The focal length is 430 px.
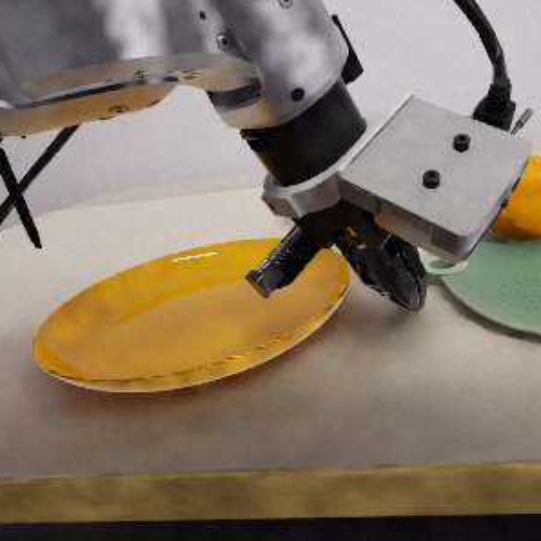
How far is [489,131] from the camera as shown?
148mm

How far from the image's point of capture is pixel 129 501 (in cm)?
18.5

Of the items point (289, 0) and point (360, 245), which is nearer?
point (289, 0)

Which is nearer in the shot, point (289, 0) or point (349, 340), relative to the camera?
point (289, 0)

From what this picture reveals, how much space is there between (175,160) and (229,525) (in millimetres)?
864

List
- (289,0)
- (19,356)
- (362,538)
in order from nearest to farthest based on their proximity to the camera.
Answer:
(289,0), (19,356), (362,538)

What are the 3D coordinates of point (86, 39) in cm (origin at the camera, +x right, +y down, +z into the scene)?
(-4.5, -5.9, 12.1)

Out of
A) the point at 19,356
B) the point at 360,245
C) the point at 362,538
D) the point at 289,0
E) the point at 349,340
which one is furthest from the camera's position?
the point at 362,538

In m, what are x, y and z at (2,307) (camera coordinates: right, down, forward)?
(-0.218, 0.032, 0.400)

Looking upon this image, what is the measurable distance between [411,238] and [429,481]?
0.09 metres

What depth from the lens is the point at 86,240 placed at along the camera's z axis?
0.58 m

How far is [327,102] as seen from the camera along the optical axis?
167mm

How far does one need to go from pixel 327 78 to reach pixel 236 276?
0.700 ft

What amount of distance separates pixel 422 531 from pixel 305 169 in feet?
3.36

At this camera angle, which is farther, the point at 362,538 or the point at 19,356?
the point at 362,538

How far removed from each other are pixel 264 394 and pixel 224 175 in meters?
0.77

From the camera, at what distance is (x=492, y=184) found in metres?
0.14

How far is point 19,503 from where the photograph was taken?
7.83 inches

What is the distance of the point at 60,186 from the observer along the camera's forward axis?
1.02m

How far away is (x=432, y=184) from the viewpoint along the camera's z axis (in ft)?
0.46

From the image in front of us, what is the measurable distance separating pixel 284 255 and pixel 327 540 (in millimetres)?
985

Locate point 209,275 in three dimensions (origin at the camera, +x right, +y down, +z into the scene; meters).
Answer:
(-0.045, 0.004, 0.362)

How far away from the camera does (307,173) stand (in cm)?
17.9
